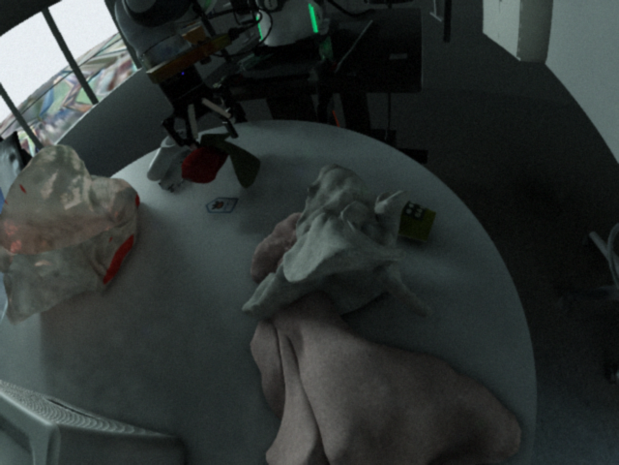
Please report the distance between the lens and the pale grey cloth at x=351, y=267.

220mm

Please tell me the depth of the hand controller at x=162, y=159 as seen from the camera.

565mm

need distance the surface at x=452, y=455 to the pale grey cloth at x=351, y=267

187mm

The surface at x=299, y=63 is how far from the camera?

627mm

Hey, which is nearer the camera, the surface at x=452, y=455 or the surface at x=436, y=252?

The surface at x=452, y=455

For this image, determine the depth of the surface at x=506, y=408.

206mm

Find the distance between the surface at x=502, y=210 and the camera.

1197mm

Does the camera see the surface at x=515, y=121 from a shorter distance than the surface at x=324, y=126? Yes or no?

No

